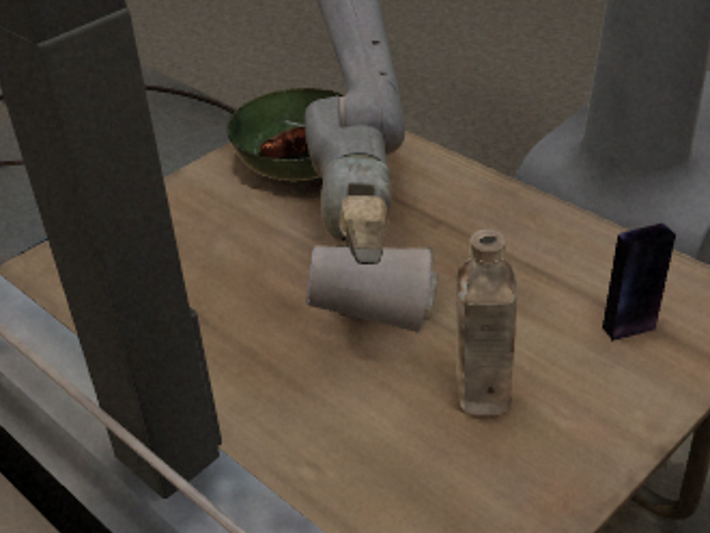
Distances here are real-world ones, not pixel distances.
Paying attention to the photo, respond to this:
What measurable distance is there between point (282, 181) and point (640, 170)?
1.942 ft

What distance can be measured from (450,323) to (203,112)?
147.3 centimetres

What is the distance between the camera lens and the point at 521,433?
1.00 m

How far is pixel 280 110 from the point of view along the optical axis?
4.812ft

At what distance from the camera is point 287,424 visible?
1.02m

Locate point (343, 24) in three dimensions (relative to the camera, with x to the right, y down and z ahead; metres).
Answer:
(-0.015, -0.310, 1.245)

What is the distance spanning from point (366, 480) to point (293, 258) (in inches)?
14.59

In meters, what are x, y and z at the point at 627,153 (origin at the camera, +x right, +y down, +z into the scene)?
(0.434, -0.180, 1.556)

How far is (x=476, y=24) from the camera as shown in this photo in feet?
9.06

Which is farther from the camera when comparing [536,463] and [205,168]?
[205,168]

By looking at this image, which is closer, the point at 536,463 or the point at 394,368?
the point at 536,463

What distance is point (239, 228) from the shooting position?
129.9cm

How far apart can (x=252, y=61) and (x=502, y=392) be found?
6.062 feet

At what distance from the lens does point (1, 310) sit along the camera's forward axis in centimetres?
64.1

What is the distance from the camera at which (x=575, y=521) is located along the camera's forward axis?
915 mm

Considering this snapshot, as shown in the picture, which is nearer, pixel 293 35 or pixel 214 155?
pixel 214 155

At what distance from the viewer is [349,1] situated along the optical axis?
4.109 feet
